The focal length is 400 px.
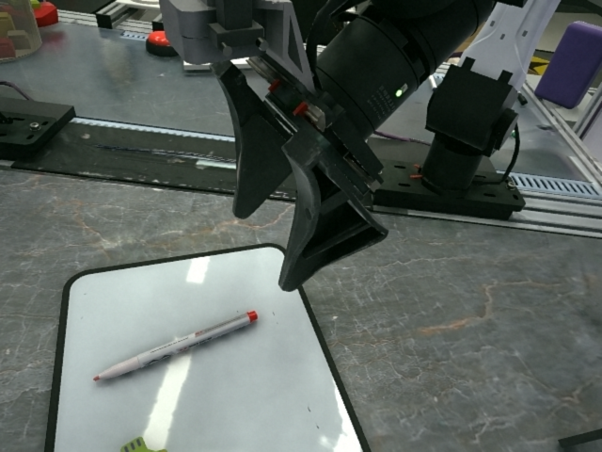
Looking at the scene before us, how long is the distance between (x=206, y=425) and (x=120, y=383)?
7.4cm

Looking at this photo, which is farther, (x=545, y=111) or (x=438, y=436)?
(x=545, y=111)

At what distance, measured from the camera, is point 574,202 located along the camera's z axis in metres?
0.579

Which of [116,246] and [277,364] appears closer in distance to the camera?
[277,364]

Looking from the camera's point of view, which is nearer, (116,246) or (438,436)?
(438,436)

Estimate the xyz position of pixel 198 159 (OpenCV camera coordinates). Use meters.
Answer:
(-0.137, -0.089, 0.539)

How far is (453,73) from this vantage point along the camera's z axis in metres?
0.416

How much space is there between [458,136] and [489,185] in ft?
0.414

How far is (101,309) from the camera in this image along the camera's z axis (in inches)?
13.85

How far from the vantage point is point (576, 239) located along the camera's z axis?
1.667 feet

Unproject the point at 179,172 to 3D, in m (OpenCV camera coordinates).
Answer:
(-0.155, -0.068, 0.512)

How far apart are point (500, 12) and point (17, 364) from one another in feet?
1.725

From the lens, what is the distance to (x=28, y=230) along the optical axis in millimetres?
416

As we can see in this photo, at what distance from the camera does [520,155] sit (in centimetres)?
65.1

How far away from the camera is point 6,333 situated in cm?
33.0

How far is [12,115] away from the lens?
1.719ft

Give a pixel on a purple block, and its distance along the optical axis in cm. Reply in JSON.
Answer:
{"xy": [560, 88], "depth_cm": 79.6}

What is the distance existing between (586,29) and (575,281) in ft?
1.789
